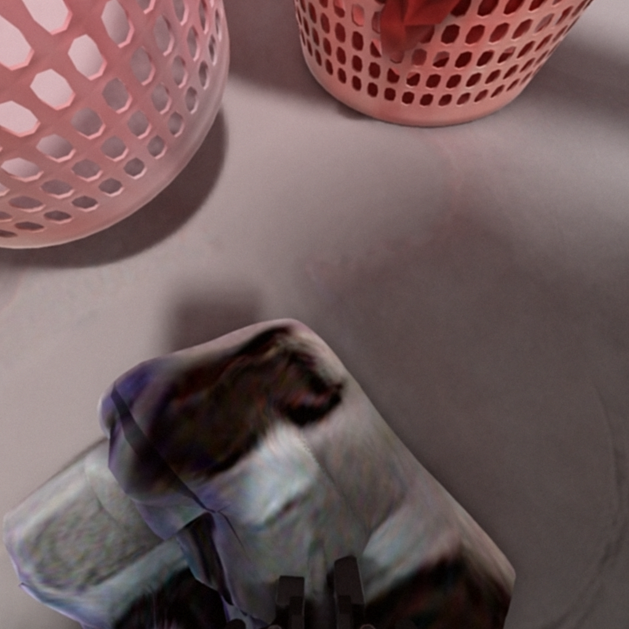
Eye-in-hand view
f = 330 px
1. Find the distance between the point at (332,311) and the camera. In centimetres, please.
20.5 cm
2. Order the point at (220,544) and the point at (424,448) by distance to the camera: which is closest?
the point at (220,544)
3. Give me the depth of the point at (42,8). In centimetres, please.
18.7 cm
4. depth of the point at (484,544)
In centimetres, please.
13.4 cm
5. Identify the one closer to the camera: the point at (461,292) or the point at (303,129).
the point at (461,292)
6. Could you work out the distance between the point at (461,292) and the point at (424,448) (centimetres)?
9.7 cm
